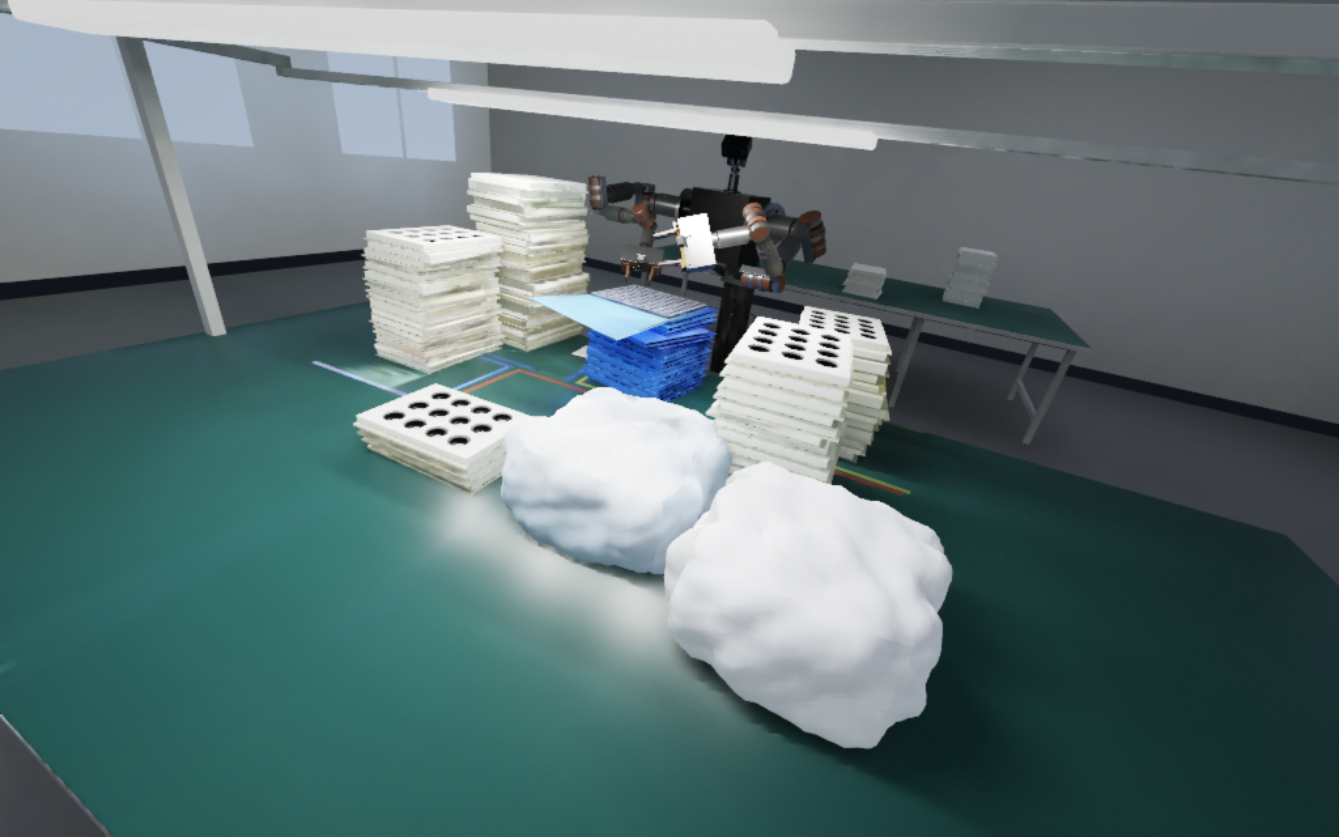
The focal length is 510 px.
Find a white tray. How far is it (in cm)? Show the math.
Pixel: (416, 237)
Edge pixels: (383, 243), (497, 235)
Span in the image = sqrt((497 - 383)^2 + (243 - 235)^2) = 114 px
True span: about 35.6 cm
Distance = focal length * true span / span in the image = 510 * 35.6 / 114 = 159.3 cm
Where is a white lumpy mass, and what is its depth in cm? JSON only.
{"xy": [748, 591], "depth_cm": 68.2}
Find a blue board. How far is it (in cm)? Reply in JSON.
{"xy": [599, 315], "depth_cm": 145.0}
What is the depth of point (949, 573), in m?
0.754
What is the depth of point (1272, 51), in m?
0.285
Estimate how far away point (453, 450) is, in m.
1.078
